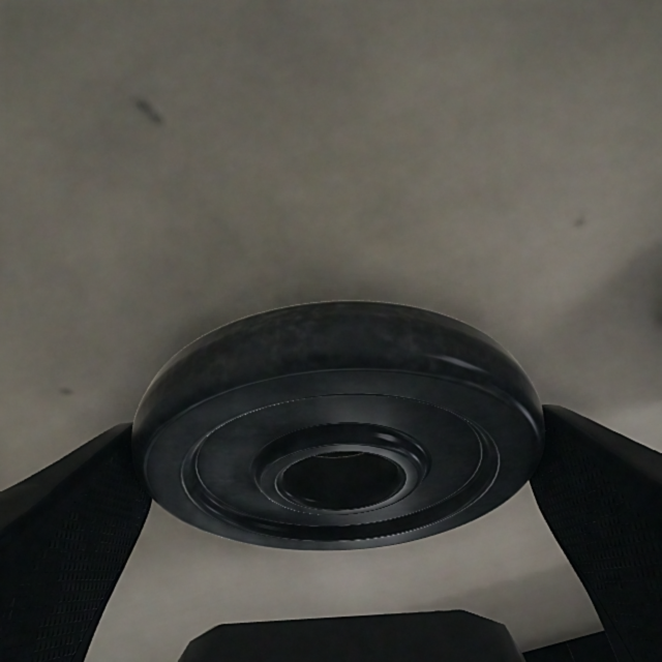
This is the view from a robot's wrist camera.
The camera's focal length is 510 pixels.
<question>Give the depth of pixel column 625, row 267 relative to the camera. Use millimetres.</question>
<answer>123 millimetres</answer>
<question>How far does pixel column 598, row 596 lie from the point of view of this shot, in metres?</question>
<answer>0.097 metres</answer>
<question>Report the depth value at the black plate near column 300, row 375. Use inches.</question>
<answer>3.4 inches</answer>
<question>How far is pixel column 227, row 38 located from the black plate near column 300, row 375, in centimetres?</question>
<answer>6.5 centimetres</answer>
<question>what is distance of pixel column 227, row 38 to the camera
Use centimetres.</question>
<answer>9.6 centimetres</answer>
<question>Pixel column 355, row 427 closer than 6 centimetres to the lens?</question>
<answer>No</answer>
